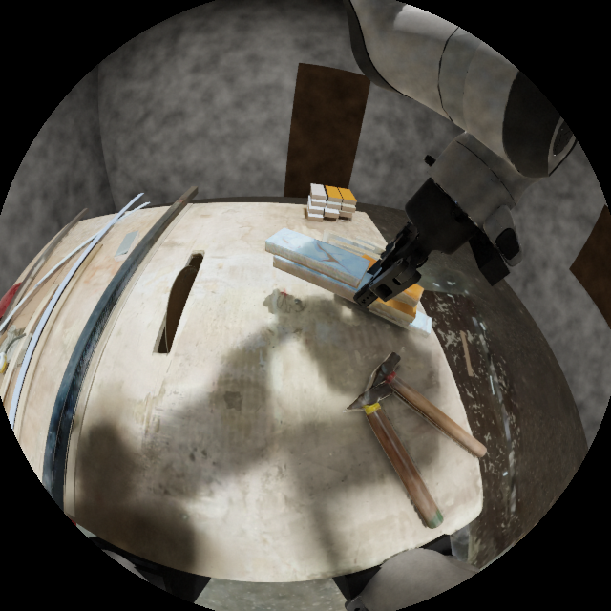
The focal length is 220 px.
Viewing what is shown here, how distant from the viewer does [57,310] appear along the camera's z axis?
32.0cm

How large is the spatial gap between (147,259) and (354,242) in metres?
0.57

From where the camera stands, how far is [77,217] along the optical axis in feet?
2.12

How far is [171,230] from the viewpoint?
60.3 cm

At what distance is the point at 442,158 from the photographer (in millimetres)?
141

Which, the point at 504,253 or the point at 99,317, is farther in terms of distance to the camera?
the point at 99,317

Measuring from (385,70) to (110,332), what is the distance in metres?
0.58

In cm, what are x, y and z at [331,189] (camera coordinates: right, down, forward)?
(10.4, -46.1, 78.5)

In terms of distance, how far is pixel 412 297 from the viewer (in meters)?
0.37

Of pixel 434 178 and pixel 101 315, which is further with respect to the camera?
pixel 101 315

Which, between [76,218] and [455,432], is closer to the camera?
[455,432]

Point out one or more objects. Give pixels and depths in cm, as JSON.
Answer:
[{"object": "wood strip", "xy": [77, 275], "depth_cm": 41.3}, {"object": "hammer", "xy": [372, 406], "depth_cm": 29.2}, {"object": "grey strip", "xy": [71, 224], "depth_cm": 59.8}, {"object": "marbled block", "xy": [346, 268], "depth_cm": 27.8}, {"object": "long pale blue strip", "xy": [57, 295], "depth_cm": 34.4}, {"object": "long dark bar", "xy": [119, 279], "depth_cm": 39.6}]

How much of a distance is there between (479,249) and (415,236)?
7.6cm

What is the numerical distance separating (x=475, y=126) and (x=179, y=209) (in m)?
0.89

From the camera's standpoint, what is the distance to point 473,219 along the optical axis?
0.462ft

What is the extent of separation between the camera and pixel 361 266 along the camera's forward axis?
0.938 ft

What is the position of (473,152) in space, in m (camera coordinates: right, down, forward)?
(0.137, -0.126, 0.111)

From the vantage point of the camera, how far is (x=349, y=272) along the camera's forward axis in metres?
0.27
